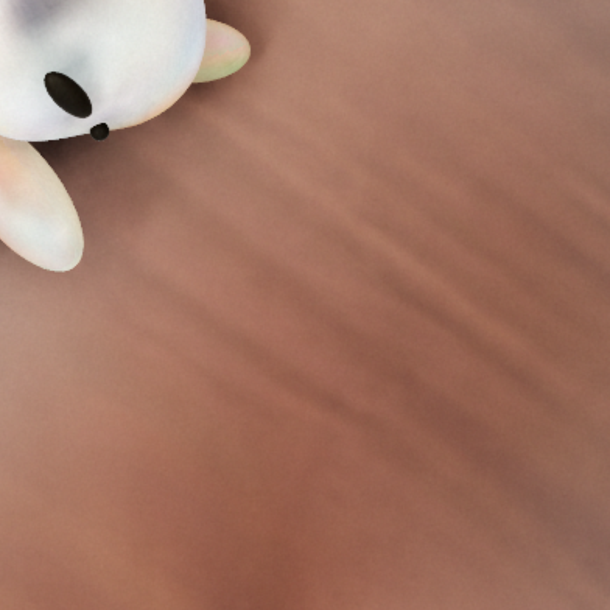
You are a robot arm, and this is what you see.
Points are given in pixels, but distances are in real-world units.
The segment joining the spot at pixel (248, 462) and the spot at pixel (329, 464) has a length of 1.3 cm.
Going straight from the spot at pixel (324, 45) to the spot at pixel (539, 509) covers 8.0 cm.
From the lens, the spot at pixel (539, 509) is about 18.1 cm away.
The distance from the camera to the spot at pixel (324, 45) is 16.2 cm.
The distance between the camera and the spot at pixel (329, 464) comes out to 17.7 cm.
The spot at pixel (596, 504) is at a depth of 18.1 cm.
